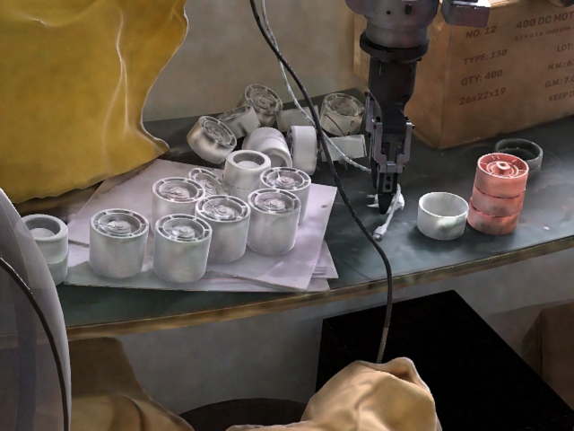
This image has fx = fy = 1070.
<question>hey which is further back, the spot at pixel x=23, y=88 or the spot at pixel x=423, y=211</question>
<answer>the spot at pixel x=423, y=211</answer>
<question>The spot at pixel x=56, y=192 to the spot at pixel x=74, y=350, how far, in cm?</question>
<answer>around 22.6 cm</answer>
<question>please estimate depth for the spot at pixel x=56, y=192
Give it in cm.</question>
<answer>around 109.6 cm</answer>
<question>Is the spot at pixel x=206, y=150 at less than 200 cm from the camera?</question>
<answer>yes</answer>
<question>Please determine whether the spot at pixel x=272, y=162 is closer to the camera than the spot at pixel x=408, y=411.</question>
<answer>no</answer>
